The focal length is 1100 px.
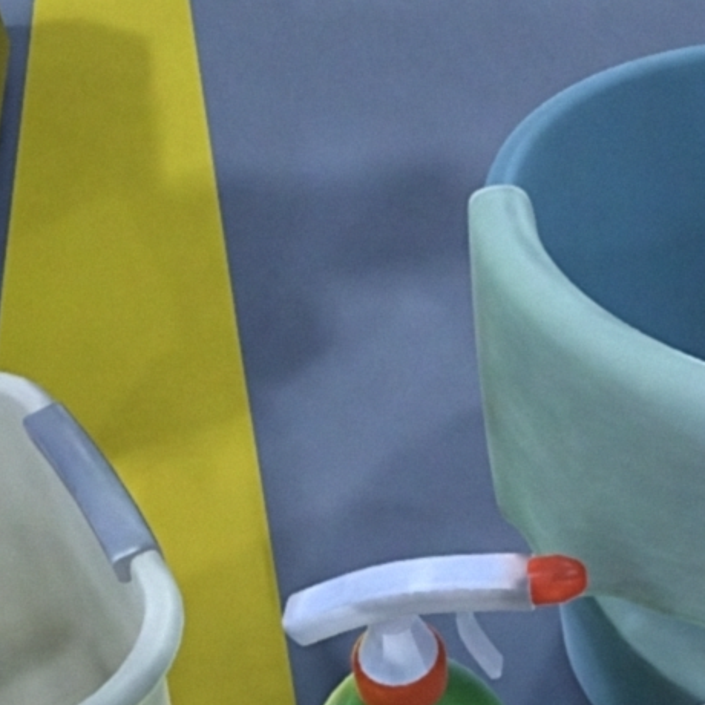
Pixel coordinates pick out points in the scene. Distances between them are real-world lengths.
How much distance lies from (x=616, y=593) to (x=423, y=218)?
497mm

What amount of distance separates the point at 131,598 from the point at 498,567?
0.512 ft

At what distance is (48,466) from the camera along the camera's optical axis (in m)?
0.470

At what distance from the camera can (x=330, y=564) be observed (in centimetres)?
57.0

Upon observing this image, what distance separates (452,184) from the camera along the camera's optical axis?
842 millimetres

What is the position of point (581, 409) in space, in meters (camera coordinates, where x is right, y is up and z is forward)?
(0.065, -0.016, 0.307)

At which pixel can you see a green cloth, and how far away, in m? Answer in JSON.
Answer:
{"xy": [633, 465], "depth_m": 0.301}

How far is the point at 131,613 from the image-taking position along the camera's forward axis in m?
0.424

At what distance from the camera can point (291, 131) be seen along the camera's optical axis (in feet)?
3.045

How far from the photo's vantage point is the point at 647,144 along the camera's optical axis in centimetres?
44.5

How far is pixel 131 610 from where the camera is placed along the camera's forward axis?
0.422 meters

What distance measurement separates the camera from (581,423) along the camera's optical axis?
12.19 inches

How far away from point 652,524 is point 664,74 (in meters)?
0.204

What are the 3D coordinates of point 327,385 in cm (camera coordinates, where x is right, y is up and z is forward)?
(-1.4, -2.1, 67.9)
